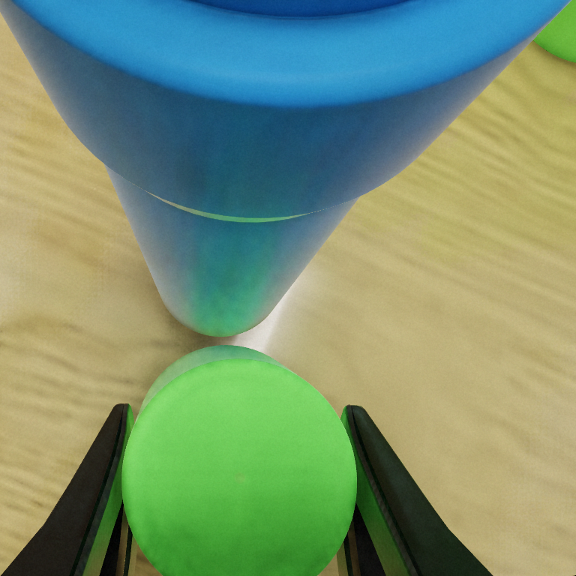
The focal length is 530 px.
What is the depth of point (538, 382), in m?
0.184
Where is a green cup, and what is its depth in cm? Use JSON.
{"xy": [265, 500], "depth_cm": 9.4}
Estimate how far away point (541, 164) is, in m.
0.200
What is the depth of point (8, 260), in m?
0.188
